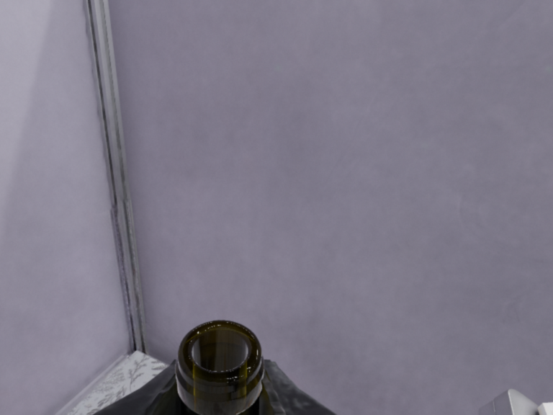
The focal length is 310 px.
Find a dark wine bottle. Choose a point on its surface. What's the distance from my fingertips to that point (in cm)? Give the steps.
Where the fingertips would meet: pixel (222, 356), depth ≈ 12.2 cm
Dark wine bottle: pixel (217, 373), depth ≈ 9.2 cm
Forward = object depth - fingertip depth = 9.2 - 12.2 = -3.0 cm
Right of the fingertips ≈ 0.0 cm
Down from the fingertips ≈ -0.9 cm
Straight-line distance = √(forward² + right² + down²) = √((-3.0)² + 0.0² + (-0.9)²) = 3.1 cm
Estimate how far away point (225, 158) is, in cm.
54.3
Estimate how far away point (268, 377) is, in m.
0.100
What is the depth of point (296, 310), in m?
0.567
